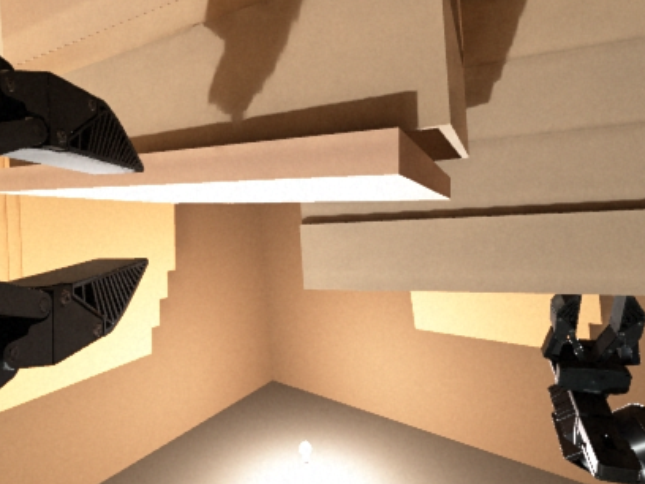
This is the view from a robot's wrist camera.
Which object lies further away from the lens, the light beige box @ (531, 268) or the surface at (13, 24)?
The light beige box @ (531, 268).
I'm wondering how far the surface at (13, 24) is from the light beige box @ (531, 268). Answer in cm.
54.4 cm.
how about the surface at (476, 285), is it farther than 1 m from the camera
Nope.
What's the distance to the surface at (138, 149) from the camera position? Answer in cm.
24.4 cm.
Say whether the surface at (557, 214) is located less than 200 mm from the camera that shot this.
Nope.
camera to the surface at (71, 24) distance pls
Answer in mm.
253 mm.
